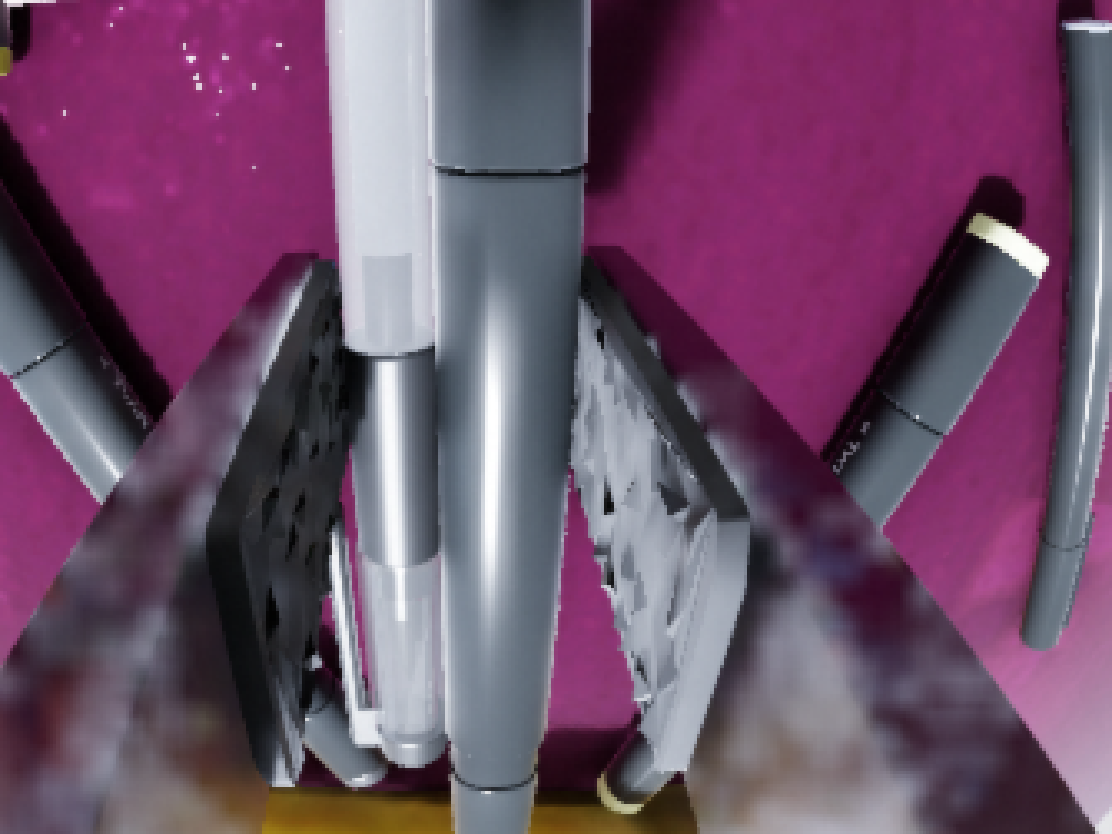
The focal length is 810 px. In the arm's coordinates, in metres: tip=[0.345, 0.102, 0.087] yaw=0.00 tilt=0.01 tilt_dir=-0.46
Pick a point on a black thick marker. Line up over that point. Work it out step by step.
Black thick marker: pixel (84, 387)
Going straight down, the gripper lands at: (444, 258)
Error right in the picture: about -0.057 m
Error up in the picture: about -0.013 m
Picture right, in the arm's axes = (cos(yaw), sin(yaw)) = (cos(0.00), sin(0.00)) = (1.000, 0.000)
Picture up, in the arm's axes = (-sin(yaw), cos(yaw)) = (0.000, 1.000)
Move = error right * picture right + error up * picture up = -0.057 * (1.000, 0.000) + (-0.013) * (0.000, 1.000) = (-0.057, -0.013) m
Goal = tip + move = (0.345, 0.102) + (-0.057, -0.013) = (0.288, 0.089) m
Length of the move = sqrt((-0.057)^2 + (-0.013)^2) = 0.058 m
Lined up before moving (within 0.02 m)? 0.058 >= 0.02, so no
